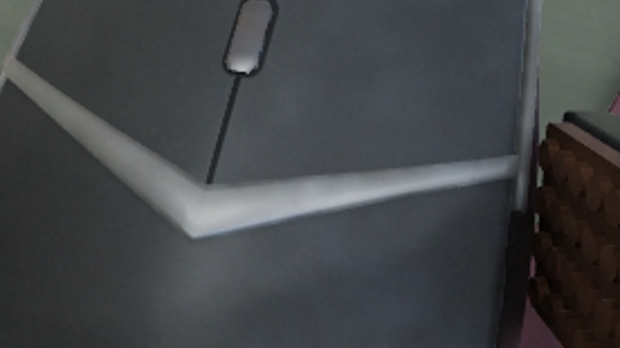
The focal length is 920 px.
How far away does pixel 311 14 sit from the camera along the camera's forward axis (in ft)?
0.302

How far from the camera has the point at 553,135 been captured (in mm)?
95

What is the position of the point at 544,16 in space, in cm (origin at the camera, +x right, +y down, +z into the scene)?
(4.2, -2.9, 17.1)

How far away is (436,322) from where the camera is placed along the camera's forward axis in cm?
8.6

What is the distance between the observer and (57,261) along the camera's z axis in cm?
8.5

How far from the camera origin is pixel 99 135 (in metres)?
0.088

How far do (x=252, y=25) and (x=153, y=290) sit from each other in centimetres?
2.8

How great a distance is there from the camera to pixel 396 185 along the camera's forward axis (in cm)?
8.8

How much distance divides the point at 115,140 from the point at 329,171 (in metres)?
0.021

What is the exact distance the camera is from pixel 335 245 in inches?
3.35

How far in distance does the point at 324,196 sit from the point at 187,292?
0.015 metres

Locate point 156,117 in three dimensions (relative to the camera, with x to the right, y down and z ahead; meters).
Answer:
(-0.015, -0.005, 0.088)

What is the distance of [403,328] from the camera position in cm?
8.5

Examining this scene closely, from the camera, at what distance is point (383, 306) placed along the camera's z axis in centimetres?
8.5

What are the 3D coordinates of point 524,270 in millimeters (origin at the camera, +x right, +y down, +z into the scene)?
(21, 9, 96)
